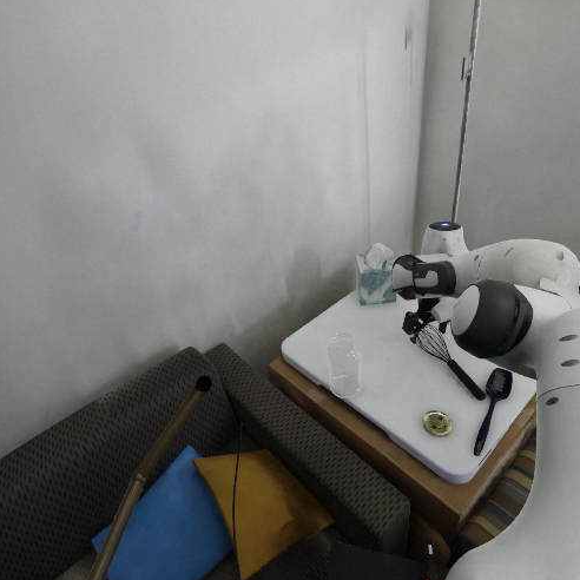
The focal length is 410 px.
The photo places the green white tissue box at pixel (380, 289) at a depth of 130 centimetres.
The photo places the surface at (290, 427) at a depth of 107 centimetres.
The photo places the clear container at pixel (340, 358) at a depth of 97 centimetres.
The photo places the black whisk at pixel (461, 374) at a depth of 104 centimetres.
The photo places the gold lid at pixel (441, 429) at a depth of 94 centimetres.
